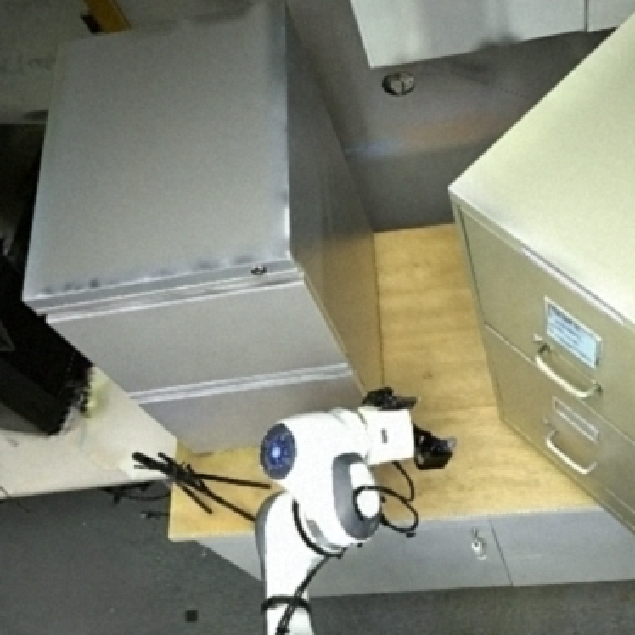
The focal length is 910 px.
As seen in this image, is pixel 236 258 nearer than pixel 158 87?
Yes

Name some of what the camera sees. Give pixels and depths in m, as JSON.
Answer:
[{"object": "grey filing cabinet", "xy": [177, 269], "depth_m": 1.225}, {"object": "paper note", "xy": [579, 338], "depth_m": 1.071}, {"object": "small black tripod", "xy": [182, 474], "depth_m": 1.625}]

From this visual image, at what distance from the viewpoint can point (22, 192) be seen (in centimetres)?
202.7

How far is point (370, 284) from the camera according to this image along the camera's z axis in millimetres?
1858

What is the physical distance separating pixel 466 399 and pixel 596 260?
32.39 inches

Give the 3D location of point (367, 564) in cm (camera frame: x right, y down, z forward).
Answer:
(11.8, 57.7, 211.4)

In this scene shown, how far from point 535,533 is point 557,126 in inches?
41.76

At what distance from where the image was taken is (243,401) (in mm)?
1588

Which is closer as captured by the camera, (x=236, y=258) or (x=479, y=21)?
(x=236, y=258)

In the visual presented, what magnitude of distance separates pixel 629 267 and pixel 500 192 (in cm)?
17.6

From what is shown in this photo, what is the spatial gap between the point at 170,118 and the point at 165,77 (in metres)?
0.083

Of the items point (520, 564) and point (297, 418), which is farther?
point (520, 564)

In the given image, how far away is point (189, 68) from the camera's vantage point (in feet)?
4.568

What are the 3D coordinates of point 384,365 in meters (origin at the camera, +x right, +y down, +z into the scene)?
(0.137, 0.098, 1.844)

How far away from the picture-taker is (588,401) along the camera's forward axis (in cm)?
123.2

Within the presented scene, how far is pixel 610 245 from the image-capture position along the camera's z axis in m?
0.977

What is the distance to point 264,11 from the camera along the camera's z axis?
4.628ft

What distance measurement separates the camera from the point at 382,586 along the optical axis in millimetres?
2344
